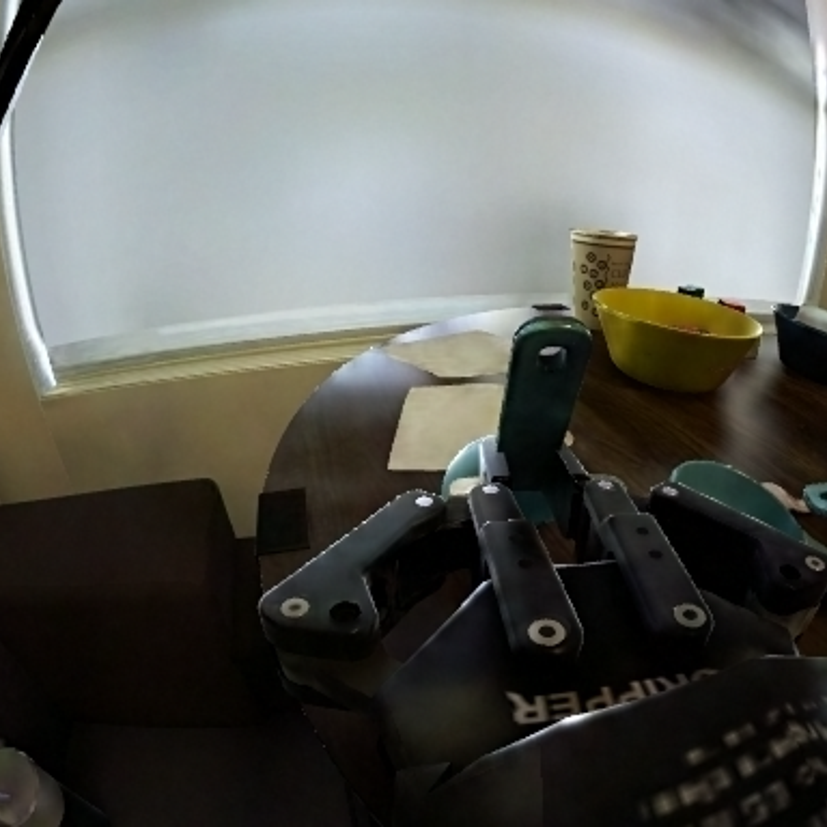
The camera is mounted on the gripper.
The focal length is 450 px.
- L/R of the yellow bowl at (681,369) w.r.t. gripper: Right.
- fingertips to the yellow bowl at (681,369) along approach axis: 18.9cm.
